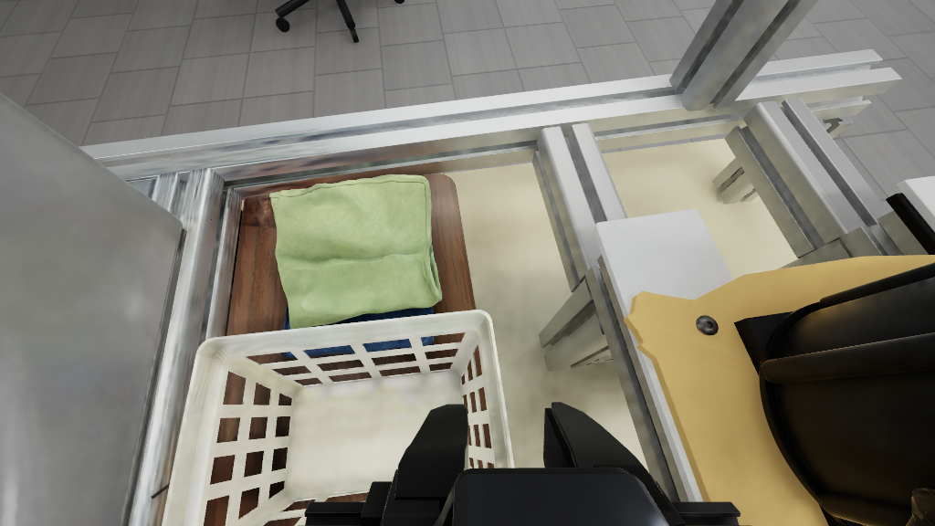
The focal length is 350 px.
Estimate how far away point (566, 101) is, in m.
0.277
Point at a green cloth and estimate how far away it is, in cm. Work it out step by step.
Location: (324, 242)
Opposite edges: (276, 260), (431, 240)
Apparent span = sqrt((431 - 276)**2 + (260 - 240)**2) = 156 px
Real span ~ 10.3 cm
Depth = focal length * real span / apparent span = 350 * 10.3 / 156 = 23.1 cm
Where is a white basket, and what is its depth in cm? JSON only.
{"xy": [377, 417], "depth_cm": 21.0}
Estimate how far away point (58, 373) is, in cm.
14.1
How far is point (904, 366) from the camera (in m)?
0.091
